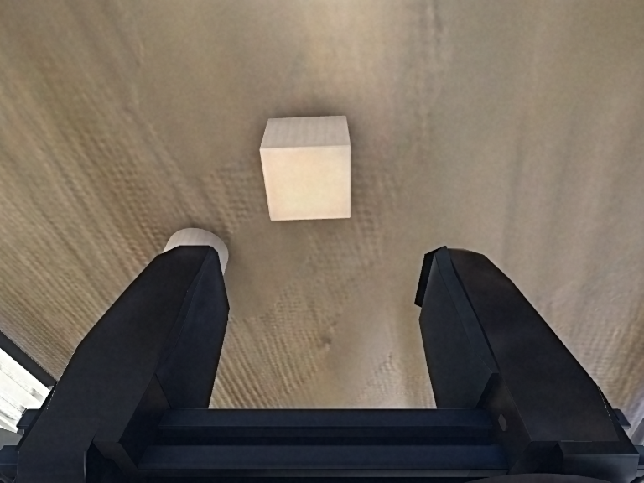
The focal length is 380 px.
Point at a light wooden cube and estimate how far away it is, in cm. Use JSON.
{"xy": [309, 152], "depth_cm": 12.7}
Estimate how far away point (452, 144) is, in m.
0.156
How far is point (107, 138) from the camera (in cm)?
15.3
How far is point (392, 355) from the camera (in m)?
0.242
